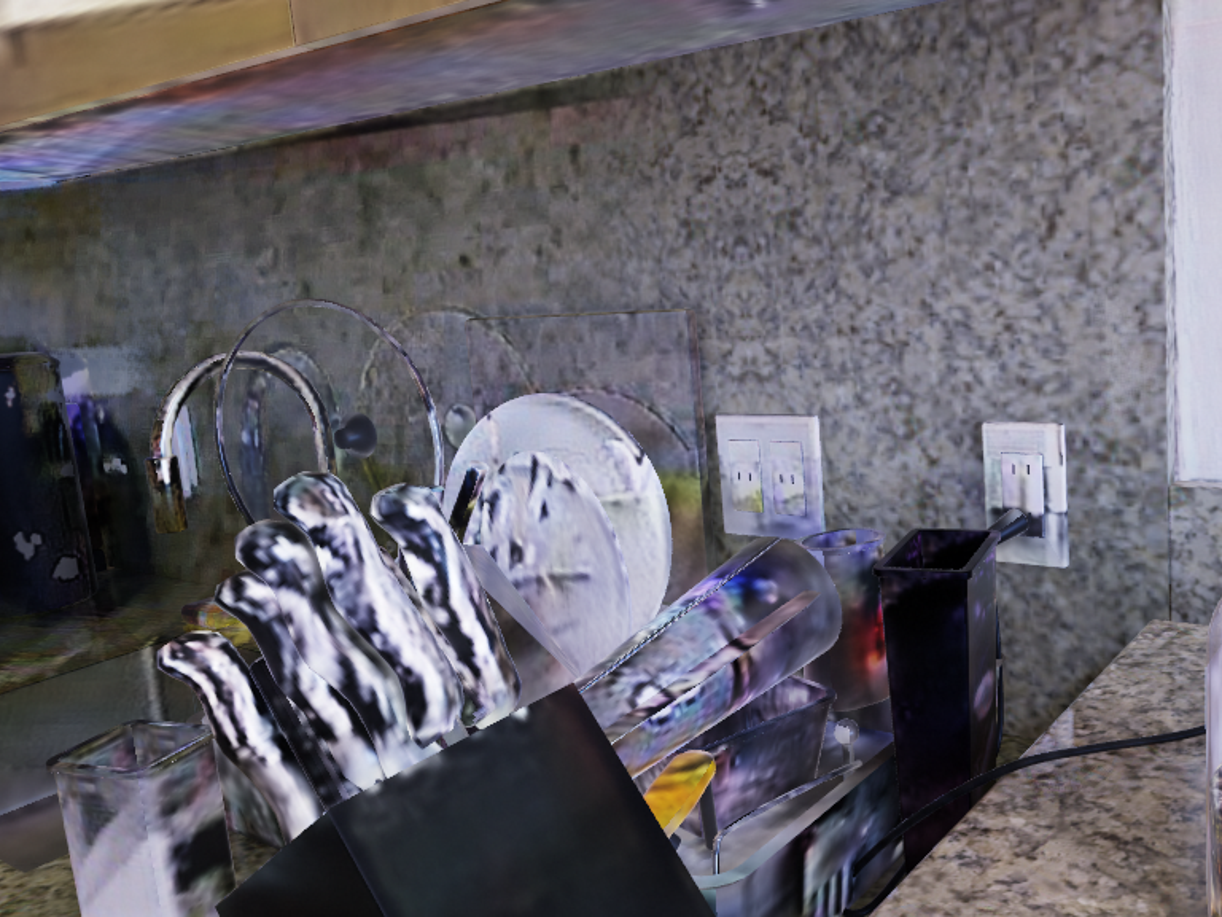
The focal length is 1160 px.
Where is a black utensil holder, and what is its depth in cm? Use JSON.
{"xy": [950, 728], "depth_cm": 69.8}
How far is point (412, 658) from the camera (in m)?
0.500
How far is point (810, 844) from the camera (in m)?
0.676
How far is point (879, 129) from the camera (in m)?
0.931
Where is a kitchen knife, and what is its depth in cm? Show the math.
Position in the image: (361, 565)
Edge pixels: (350, 624), (403, 591)
Span in the image = √((403 − 350)² + (624 − 591)²) = 62 px
Real span ≈ 2.6 cm
Depth = focal length × real span ÷ span in the image = 1160 × 2.6 ÷ 62 = 48.6 cm
